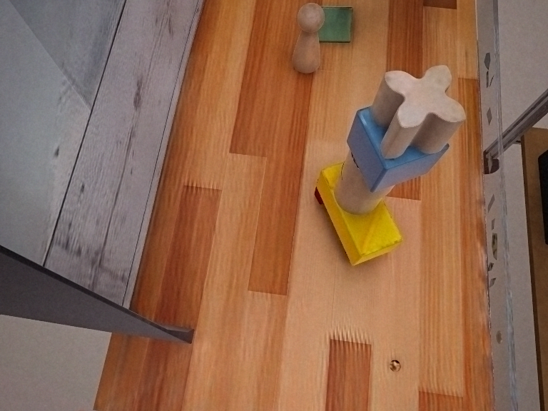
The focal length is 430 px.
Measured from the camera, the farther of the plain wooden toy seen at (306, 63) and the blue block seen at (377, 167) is the plain wooden toy.
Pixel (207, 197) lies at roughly 327 mm from the camera.
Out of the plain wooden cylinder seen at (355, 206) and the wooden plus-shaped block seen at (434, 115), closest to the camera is the wooden plus-shaped block.
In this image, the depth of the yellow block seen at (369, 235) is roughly 256 mm.
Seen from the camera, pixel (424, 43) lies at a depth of 376 mm.
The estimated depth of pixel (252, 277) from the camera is 306 mm.
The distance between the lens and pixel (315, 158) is 338 mm.
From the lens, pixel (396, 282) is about 306 mm away.
